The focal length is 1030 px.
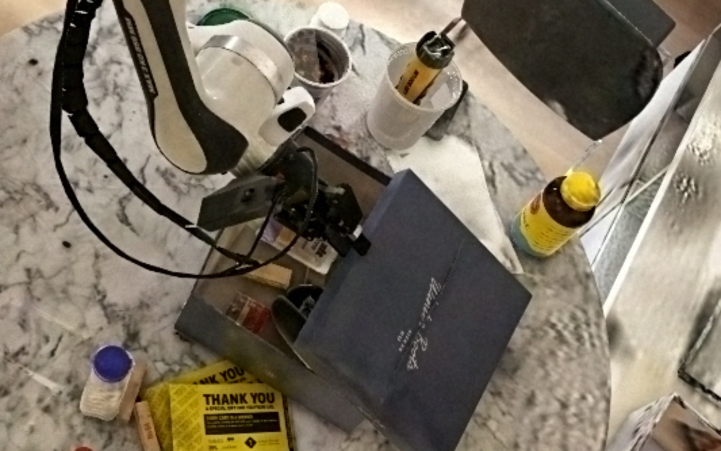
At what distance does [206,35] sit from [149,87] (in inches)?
4.73

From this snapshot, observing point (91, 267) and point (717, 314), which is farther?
point (717, 314)

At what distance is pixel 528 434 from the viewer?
146.3 centimetres

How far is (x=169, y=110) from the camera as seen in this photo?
104.9 centimetres

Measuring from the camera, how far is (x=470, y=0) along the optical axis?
6.858ft

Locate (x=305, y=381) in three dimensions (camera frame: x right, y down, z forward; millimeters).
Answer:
(-69, 196, 1302)

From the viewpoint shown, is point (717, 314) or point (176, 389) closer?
point (176, 389)

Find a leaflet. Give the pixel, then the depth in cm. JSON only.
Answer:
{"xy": [231, 373], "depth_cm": 136.4}

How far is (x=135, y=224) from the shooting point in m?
1.415

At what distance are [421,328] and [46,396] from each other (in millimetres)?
471

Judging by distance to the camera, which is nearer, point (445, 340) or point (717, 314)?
point (445, 340)

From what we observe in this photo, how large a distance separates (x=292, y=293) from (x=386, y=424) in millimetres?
241

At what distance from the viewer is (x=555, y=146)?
2.686 meters

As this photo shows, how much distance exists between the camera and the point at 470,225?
1.577 m

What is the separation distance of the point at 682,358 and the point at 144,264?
105.8cm

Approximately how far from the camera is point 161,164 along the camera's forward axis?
146.5cm

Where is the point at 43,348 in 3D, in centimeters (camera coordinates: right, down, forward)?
(-38.8, 15.3, 130.6)

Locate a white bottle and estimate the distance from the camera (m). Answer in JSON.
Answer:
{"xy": [102, 396], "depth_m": 1.206}

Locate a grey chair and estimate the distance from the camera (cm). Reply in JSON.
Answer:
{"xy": [579, 44], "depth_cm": 191.0}

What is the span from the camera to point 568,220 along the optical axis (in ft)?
4.877
